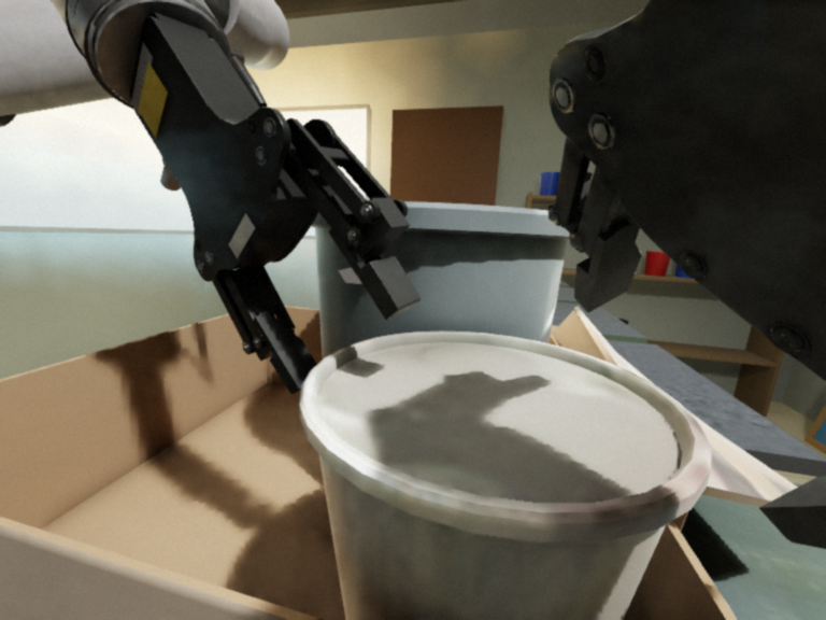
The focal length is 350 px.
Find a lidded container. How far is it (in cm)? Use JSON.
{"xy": [418, 503], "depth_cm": 6.8}
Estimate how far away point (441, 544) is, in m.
0.074
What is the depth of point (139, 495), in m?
0.250
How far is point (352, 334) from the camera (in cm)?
20.9
